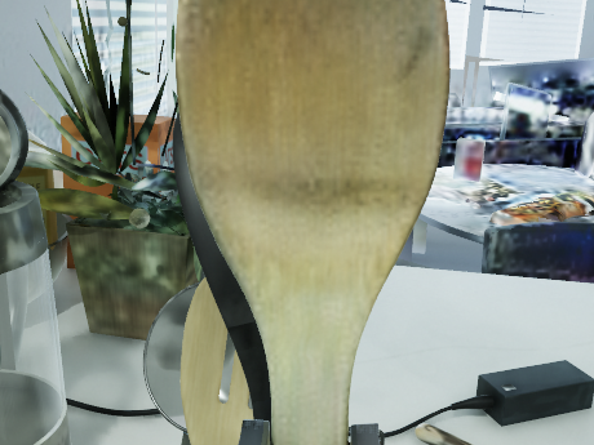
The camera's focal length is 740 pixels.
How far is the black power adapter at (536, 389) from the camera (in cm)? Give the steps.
Actual span ≈ 5.5 cm
Edges: (532, 365), (541, 417)
Span in pixels = √((541 − 532)² + (417 − 365)²) = 53 px
Depth = focal length × actual span / span in pixels = 740 × 5.5 / 53 = 76.8 cm
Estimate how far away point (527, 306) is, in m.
0.991
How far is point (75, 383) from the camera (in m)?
0.735
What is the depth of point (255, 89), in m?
0.169
